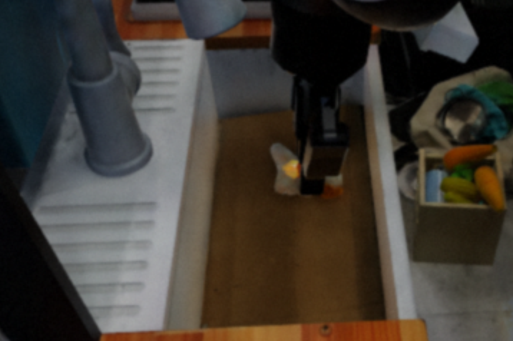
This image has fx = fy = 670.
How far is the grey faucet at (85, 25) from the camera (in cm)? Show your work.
Physical size ≈ 2.2 cm
Opposite edges: (64, 32), (98, 22)
Size in the image = √((98 − 64)² + (32 − 22)²) = 35 px
Depth = focal length × physical size / size in the image = 670 × 2.2 / 35 = 42.1 cm
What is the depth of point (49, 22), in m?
0.464
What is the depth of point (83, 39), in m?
0.427
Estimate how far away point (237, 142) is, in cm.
66.5
